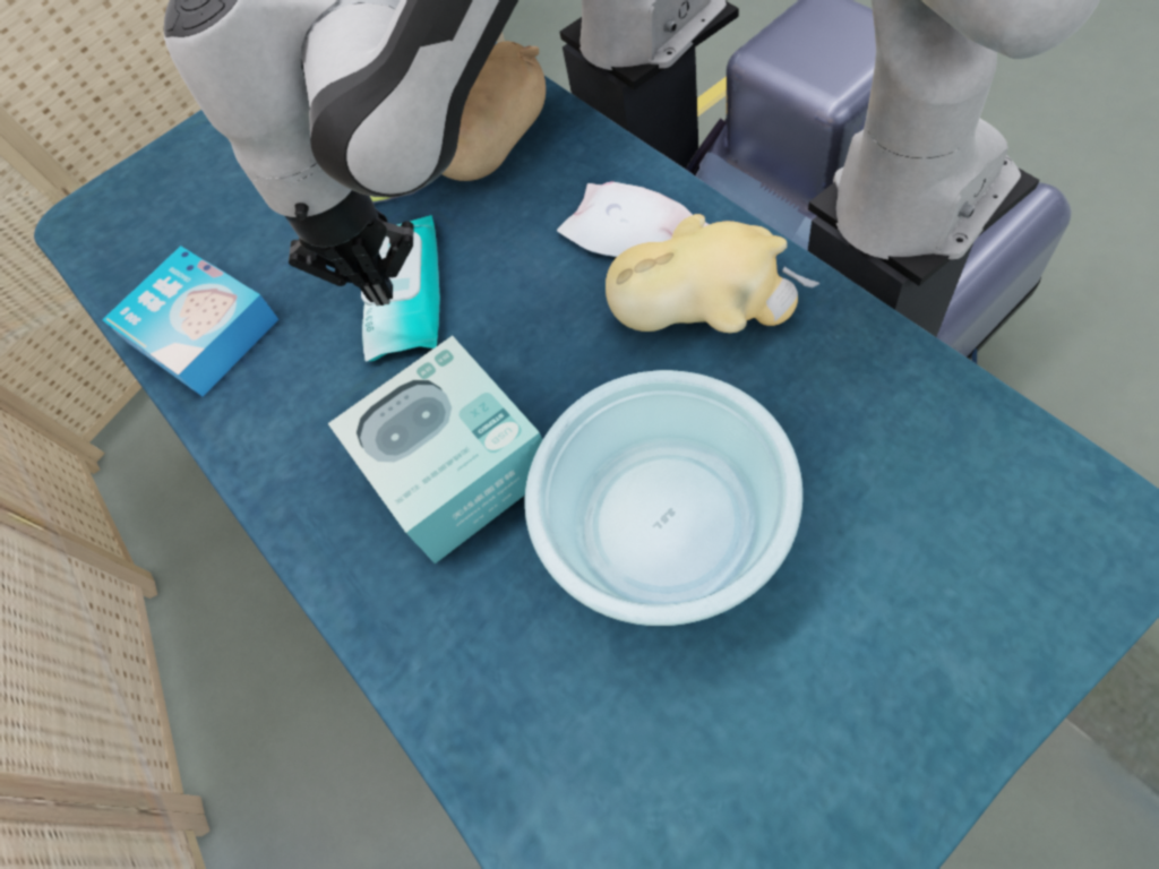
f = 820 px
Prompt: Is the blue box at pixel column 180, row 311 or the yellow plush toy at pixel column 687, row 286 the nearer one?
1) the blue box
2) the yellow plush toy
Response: 2)

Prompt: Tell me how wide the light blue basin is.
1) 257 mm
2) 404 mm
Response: 1)

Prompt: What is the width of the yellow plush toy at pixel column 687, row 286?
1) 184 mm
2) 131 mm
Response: 1)

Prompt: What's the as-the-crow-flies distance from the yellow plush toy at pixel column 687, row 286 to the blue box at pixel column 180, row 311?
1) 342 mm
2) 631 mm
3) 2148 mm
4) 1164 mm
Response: 2)

